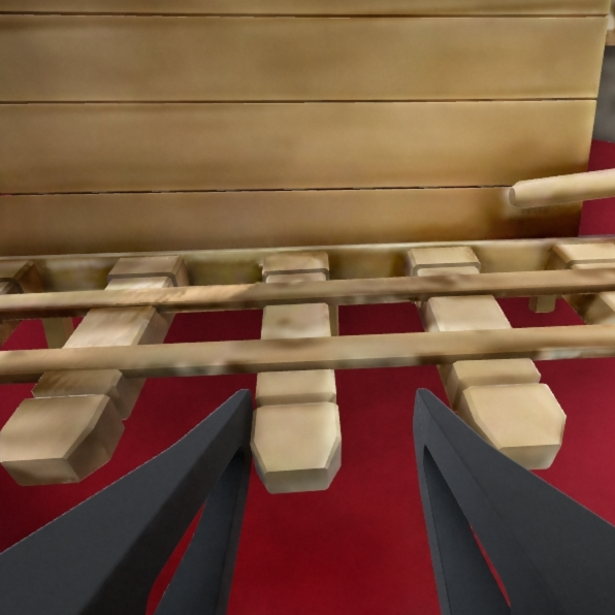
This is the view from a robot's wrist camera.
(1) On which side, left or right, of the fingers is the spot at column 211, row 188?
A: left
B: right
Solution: A: left
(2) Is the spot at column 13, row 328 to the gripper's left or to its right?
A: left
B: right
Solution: A: left
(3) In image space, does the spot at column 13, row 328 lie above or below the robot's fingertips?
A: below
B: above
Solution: B: above
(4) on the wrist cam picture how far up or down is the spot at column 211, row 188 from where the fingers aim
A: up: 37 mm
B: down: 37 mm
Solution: A: up: 37 mm
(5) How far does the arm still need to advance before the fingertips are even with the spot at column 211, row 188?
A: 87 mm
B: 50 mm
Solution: A: 87 mm
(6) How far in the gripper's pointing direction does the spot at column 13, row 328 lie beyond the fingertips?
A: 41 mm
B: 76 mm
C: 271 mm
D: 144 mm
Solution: A: 41 mm
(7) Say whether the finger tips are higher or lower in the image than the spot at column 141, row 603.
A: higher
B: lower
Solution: A: higher
